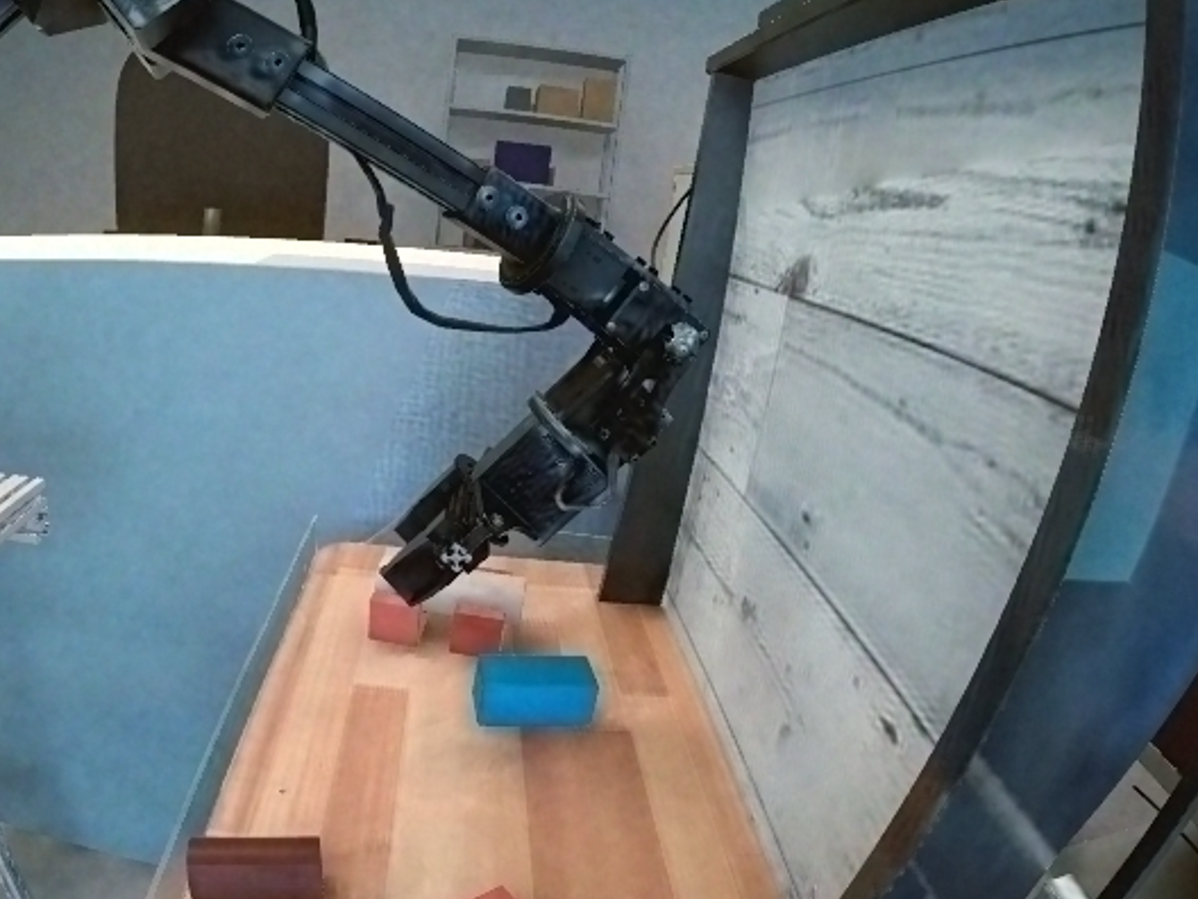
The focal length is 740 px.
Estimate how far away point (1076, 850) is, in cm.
86.3
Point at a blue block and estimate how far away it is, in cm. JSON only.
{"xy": [550, 693], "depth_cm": 36.2}
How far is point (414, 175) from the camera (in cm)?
25.8
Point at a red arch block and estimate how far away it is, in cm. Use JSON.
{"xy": [484, 632], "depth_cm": 41.7}
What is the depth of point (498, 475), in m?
0.340
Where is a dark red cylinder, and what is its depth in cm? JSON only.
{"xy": [284, 879], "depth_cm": 23.5}
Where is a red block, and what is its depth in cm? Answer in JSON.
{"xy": [398, 629], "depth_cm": 42.3}
